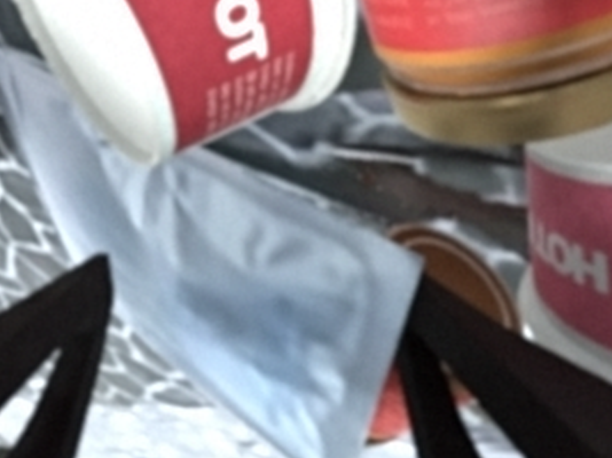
Am I right that point [569, 166] is closer to the camera than point [324, 395], or not?
=> Yes.
Estimate depth: the silver foil pouch at [184, 227]. No need to be exact.
=> Roughly 13 centimeters.
How far does the camera sit from point [46, 431]? No need to be exact.
=> It's about 9 centimeters away.
What distance separates point [603, 40] from the camera? No need to be exact.
=> 7 centimeters from the camera.
Point [63, 395] from the silver foil pouch at [184, 227], distance? No need to be exact.
=> About 5 centimeters, straight-line.
How far off is point [569, 166] from point [603, 40]? No need to be exact.
=> Estimated: 2 centimeters.
i need the depth for point [76, 312]
No need to be exact.
=> Somewhere near 9 centimeters.
